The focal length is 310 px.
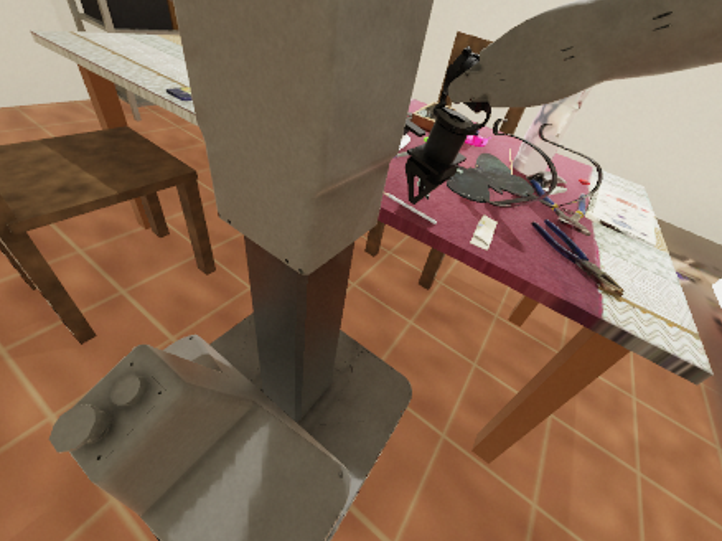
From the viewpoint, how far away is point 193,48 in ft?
0.934

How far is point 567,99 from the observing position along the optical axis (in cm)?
62.7

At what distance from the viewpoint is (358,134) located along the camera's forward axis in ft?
0.934

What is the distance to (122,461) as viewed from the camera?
0.372 metres

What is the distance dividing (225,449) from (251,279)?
25.1cm

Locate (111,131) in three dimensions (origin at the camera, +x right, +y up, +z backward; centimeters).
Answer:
(-83.5, 50.8, -113.5)

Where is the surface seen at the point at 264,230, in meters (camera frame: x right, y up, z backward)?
(-0.105, 0.056, -0.380)

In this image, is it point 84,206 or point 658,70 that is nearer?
point 658,70

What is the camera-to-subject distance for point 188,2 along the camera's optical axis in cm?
25.7

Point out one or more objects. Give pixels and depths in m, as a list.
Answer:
- white printed paper (628,221): 0.650 m
- blue handled pliers (582,261): 0.511 m
- chair (71,187): 0.905 m

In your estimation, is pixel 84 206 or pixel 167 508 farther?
pixel 84 206

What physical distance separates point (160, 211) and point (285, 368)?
1.117 meters

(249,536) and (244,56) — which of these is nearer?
(244,56)

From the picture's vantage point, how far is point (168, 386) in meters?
0.387

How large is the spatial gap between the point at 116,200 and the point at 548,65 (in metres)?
1.065

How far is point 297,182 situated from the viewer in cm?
29.6

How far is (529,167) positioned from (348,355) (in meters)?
0.725

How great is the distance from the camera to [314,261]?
0.375 m
